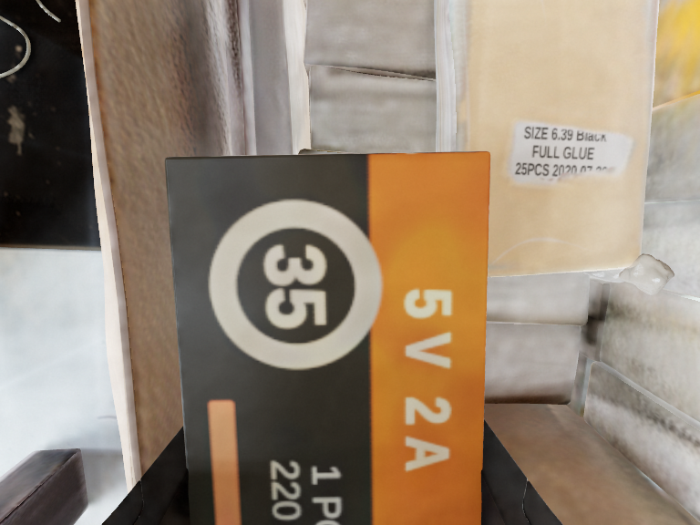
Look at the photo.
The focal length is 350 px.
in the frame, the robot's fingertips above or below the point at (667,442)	above
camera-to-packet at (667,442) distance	16.0 cm
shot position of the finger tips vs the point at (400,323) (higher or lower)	lower
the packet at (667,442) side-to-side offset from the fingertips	right by 14.9 cm
